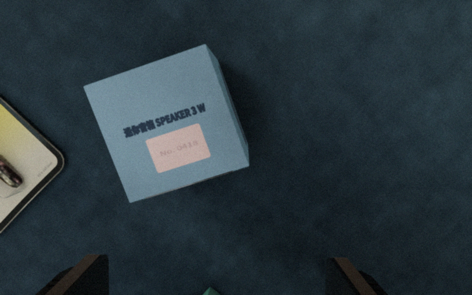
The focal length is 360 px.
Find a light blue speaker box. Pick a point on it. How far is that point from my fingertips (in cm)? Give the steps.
Where the fingertips would meet: pixel (218, 272), depth ≈ 14.6 cm
Light blue speaker box: pixel (186, 126), depth ≈ 19.3 cm
Ahead = object depth − fingertip depth = 19.3 − 14.6 = 4.7 cm
Right of the fingertips ≈ -2.0 cm
Down from the fingertips ≈ -6.3 cm
Straight-line distance = √(ahead² + right² + down²) = √(4.7² + (-2.0)² + (-6.3)²) = 8.1 cm
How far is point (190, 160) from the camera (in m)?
0.20
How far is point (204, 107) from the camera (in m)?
0.19
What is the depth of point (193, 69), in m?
0.19
